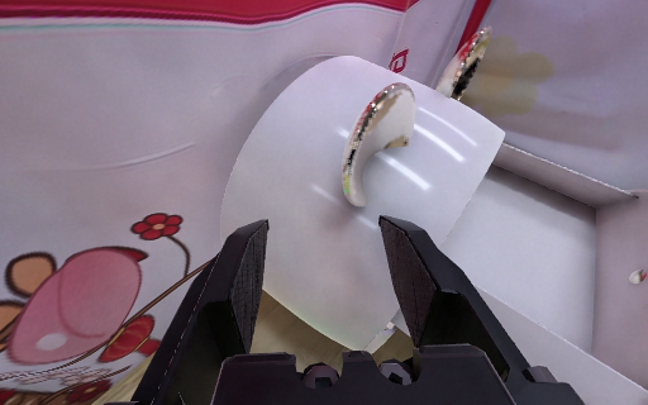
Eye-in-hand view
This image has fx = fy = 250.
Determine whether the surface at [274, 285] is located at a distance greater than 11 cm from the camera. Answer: Yes.
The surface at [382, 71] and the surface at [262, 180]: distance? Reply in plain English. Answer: The Euclidean distance from the surface at [382, 71] to the surface at [262, 180] measures 13.1 cm.
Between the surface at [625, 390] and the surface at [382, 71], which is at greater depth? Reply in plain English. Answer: From the camera's viewpoint, the farther of the surface at [625, 390] and the surface at [382, 71] is the surface at [382, 71].
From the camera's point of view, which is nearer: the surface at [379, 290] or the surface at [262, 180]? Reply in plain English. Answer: The surface at [379, 290] and the surface at [262, 180] differ in depth, and the closer of them is the surface at [379, 290].
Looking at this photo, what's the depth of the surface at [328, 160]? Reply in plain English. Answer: From the viewpoint of this photo, the surface at [328, 160] is 15.2 cm away.
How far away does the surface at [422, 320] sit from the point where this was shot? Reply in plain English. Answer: In camera coordinates, the surface at [422, 320] has a depth of 7.0 cm.
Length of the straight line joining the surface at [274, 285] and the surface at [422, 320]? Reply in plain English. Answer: The surface at [274, 285] and the surface at [422, 320] sit about 13.9 cm from each other.
